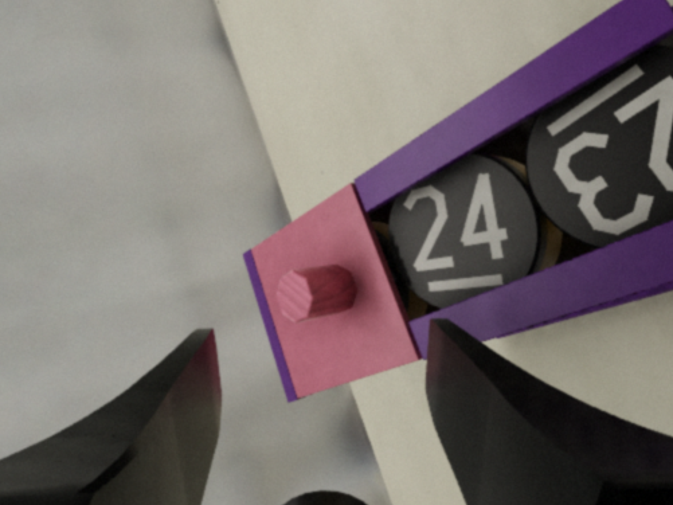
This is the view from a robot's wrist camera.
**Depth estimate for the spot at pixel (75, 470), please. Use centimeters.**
The camera is 5.8 centimeters from the spot at pixel (75, 470).

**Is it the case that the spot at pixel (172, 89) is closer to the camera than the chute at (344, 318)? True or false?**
false

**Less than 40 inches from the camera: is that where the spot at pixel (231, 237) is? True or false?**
true

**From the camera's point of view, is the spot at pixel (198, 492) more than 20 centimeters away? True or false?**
false

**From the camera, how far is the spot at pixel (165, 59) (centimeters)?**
That's 49.4 centimeters.

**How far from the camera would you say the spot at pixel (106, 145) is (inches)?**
Estimated at 17.3 inches.

